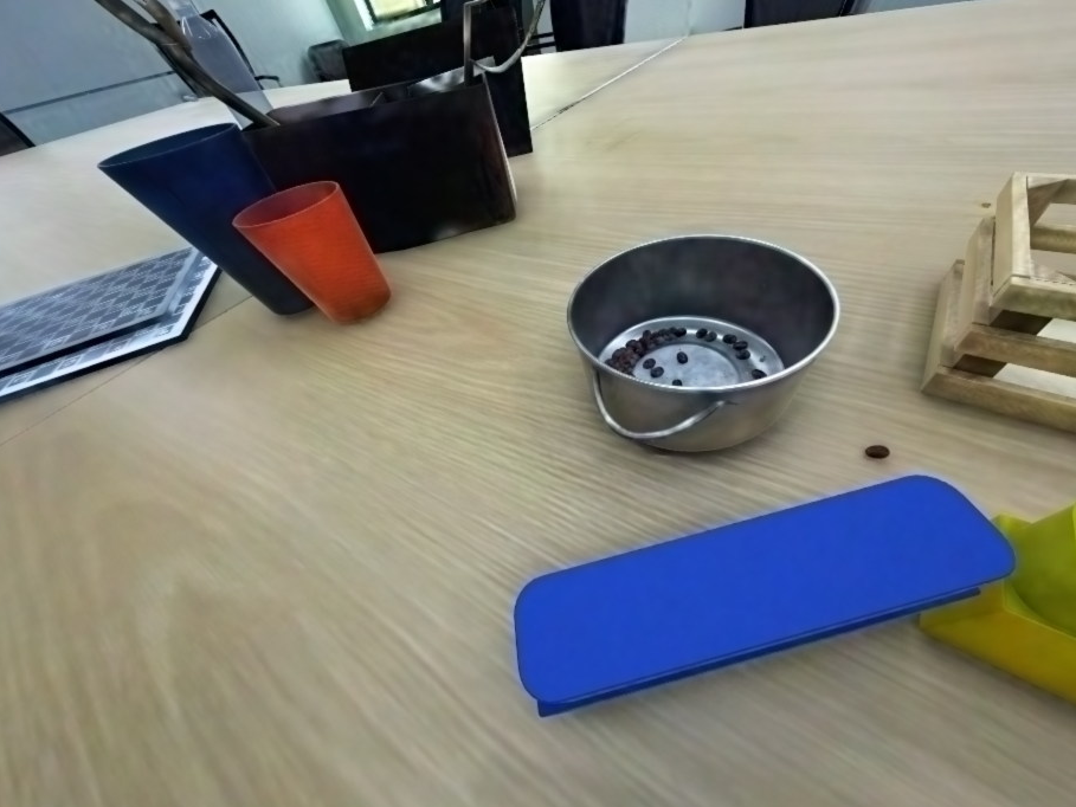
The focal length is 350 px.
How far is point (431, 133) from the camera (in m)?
0.32
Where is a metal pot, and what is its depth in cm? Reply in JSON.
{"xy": [754, 305], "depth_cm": 20.9}
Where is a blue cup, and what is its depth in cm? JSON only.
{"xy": [206, 182], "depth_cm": 24.2}
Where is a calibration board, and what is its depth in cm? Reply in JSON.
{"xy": [4, 328], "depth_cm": 37.8}
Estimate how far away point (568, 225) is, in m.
0.36
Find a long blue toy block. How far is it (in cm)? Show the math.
Location: (886, 568)
Endpoints: (517, 654), (990, 521)
Span in the image = sqrt((990 - 517)^2 + (654 - 521)^2) = 491 px
True span: about 12.3 cm
Distance = focal length * true span / span in the image = 350 * 12.3 / 491 = 8.8 cm
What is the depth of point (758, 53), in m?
0.70
